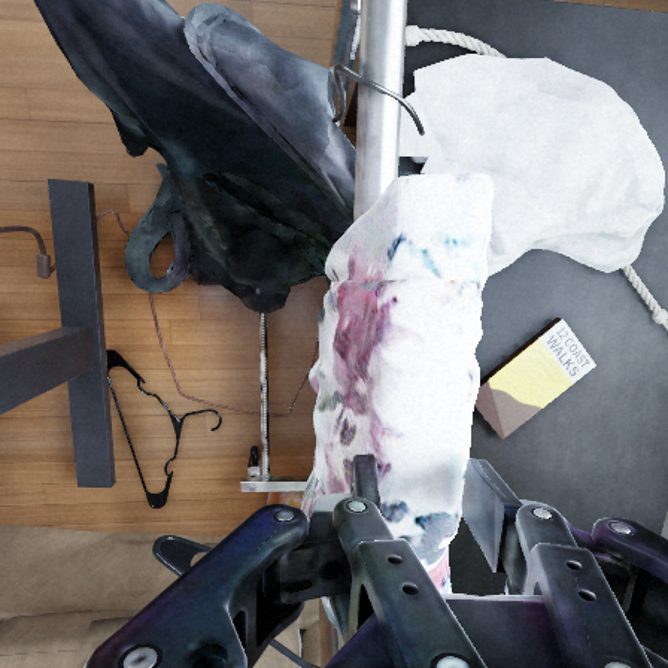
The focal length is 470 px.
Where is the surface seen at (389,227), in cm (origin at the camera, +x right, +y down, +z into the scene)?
(1.9, -3.5, 16.2)

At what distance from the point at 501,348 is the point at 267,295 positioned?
48.3 centimetres

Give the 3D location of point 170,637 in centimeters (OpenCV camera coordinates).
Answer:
(-2.7, 5.0, 7.3)

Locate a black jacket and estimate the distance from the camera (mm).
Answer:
(128, 46), 359 mm

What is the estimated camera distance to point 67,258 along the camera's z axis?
0.954m

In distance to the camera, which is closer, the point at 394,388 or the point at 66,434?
the point at 394,388

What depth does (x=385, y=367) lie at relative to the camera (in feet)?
0.536

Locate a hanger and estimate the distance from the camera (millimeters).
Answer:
[115, 357], 1104 millimeters

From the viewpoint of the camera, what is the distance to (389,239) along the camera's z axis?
16.2 cm

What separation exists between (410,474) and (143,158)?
1058 mm

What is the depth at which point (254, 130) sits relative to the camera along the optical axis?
0.397 metres

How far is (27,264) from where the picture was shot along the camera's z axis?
1.070 m

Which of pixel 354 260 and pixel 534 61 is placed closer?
pixel 354 260

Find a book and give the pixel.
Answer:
[533,369]

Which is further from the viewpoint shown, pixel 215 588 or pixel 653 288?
pixel 653 288

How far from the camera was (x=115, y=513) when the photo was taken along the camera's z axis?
3.831ft

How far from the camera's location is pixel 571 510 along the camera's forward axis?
0.724m

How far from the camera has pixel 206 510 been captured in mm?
1177

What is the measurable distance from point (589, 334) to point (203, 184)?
70.4 cm

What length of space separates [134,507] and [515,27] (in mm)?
1223
